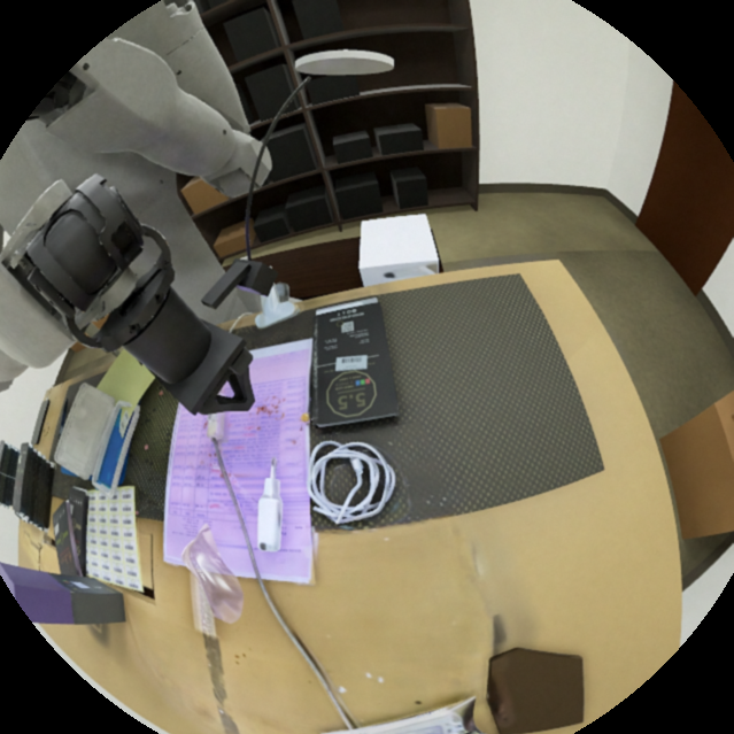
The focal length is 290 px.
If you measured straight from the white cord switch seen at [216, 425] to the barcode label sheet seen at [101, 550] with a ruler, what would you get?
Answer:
13.5 inches
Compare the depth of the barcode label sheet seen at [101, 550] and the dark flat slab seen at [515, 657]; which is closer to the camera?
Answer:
the dark flat slab
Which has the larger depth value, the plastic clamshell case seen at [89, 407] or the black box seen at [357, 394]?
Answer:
the plastic clamshell case
